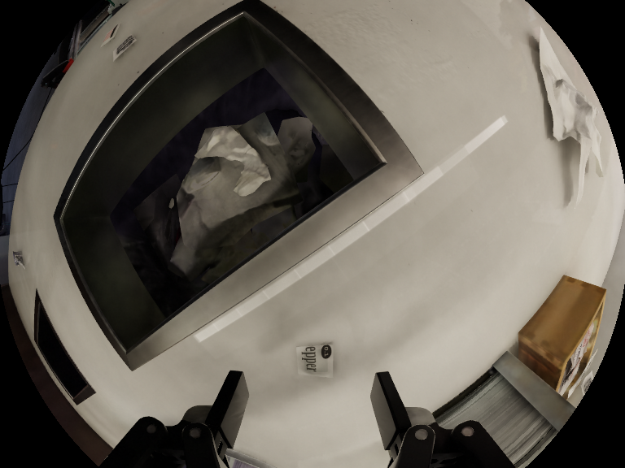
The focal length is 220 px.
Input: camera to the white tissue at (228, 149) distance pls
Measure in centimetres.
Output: 27.6 cm
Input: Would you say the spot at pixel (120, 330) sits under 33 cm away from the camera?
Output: Yep
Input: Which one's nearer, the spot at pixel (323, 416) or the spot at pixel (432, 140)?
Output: The spot at pixel (432, 140)
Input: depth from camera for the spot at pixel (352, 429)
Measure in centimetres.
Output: 13.0 cm
